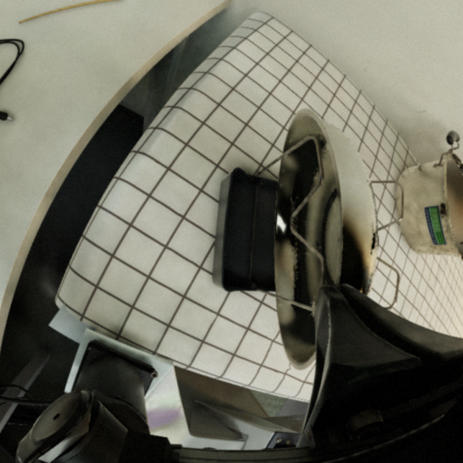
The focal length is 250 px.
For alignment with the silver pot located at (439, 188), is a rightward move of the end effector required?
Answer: Yes
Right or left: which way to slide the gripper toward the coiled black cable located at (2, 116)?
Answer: left
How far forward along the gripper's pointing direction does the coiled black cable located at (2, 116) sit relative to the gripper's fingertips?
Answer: Approximately 12.9 centimetres.
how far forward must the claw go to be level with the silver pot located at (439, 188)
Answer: 26.5 centimetres or so.
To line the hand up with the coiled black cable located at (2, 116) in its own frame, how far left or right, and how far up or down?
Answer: The gripper should go 34.2 centimetres left and 15.9 centimetres up.
